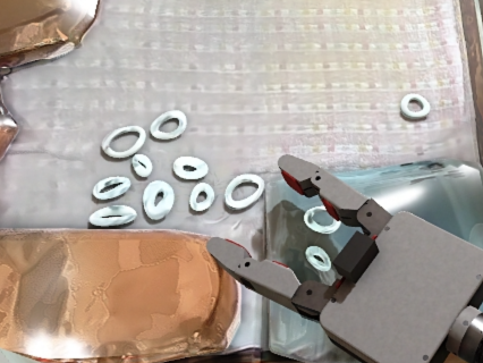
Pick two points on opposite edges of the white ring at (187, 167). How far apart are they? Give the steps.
True span ≈ 4.0 cm
Edge pixels: (173, 167), (207, 167)
Apparent span = 207 - 173 = 34 px
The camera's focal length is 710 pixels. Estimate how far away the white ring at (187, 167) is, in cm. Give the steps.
Depth = focal length * true span / apparent span = 710 * 4.0 / 34 = 83.5 cm
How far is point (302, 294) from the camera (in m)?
0.694
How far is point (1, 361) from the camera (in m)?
0.464
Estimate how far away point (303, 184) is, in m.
0.782
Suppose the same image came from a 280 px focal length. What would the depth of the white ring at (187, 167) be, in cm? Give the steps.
Depth = focal length * true span / apparent span = 280 * 4.0 / 34 = 32.9 cm
